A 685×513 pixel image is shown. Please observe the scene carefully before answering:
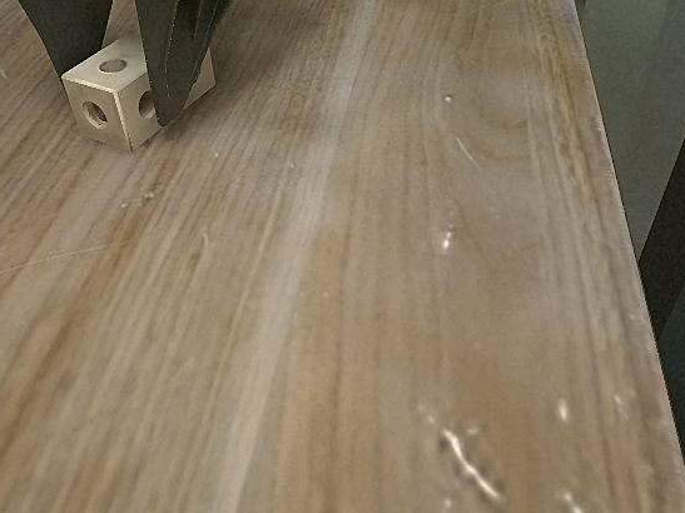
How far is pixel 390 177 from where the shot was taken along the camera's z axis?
26.2 cm

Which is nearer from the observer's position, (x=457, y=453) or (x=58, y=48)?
(x=457, y=453)

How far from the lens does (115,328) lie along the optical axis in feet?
0.694

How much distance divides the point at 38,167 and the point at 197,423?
147 mm

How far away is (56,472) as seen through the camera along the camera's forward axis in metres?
0.178

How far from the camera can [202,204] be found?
25.3 centimetres

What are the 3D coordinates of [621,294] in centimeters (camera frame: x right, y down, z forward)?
(8.7, 1.2, 21.7)

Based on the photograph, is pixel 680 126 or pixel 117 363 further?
pixel 680 126

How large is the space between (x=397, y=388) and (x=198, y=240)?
91mm

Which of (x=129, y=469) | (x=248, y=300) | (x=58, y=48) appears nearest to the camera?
(x=129, y=469)

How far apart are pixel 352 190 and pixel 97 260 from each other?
0.315 feet

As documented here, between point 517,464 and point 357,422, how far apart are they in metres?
0.042

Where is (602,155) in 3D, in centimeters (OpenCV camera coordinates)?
(10.2, -4.0, 26.8)

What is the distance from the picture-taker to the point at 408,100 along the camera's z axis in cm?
30.1

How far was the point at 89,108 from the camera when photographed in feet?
0.909

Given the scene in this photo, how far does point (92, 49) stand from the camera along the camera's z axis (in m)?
0.291

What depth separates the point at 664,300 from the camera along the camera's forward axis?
85.8 cm

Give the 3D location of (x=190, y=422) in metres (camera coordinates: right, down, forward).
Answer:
(-0.042, 0.046, 0.187)

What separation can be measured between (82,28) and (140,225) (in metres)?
0.102

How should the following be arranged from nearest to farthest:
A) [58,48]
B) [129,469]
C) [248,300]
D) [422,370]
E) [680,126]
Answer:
[129,469] < [422,370] < [248,300] < [58,48] < [680,126]

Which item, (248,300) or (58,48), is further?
(58,48)

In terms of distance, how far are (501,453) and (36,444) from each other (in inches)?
4.88

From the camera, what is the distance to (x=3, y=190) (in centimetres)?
26.3
